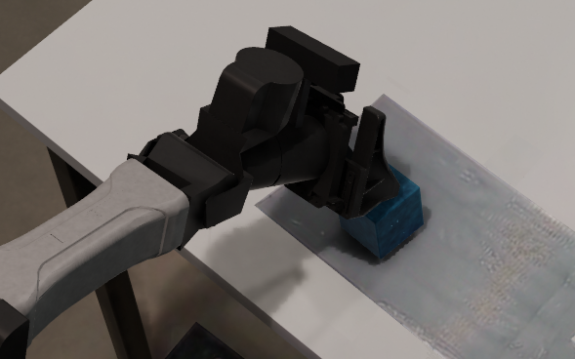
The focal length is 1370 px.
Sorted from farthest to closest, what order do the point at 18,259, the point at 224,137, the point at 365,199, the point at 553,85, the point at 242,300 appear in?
the point at 553,85
the point at 242,300
the point at 365,199
the point at 224,137
the point at 18,259

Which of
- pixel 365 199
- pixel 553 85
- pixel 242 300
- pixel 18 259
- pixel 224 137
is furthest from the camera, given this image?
pixel 553 85

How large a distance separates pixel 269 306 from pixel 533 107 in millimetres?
351

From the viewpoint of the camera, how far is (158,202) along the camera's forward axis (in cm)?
102.5

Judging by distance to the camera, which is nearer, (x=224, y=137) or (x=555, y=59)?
(x=224, y=137)

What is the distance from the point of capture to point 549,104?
140.6 cm

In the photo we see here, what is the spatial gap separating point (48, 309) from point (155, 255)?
0.115 m

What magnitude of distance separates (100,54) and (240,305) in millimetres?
767

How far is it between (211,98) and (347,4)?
18.9 centimetres

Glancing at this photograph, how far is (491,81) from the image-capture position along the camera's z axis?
1.425 metres

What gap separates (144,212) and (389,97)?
0.468m

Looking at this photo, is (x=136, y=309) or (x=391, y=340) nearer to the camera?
(x=391, y=340)

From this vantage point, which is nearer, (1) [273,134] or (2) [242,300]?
(1) [273,134]

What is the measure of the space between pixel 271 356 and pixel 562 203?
2.780 feet

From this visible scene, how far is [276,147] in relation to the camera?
1.140 metres

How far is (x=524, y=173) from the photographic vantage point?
136.3 centimetres

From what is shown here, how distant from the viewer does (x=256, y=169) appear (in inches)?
44.35

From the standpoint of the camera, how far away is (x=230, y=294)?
1.329 m

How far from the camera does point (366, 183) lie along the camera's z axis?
121.7 cm

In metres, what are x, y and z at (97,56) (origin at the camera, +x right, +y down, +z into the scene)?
(-0.204, -0.132, 1.465)

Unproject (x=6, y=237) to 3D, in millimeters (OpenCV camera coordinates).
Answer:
(-457, 94, 2230)

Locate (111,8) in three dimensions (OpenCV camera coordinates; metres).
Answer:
(-0.193, -0.188, 1.499)

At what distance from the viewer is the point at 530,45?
144.8 cm
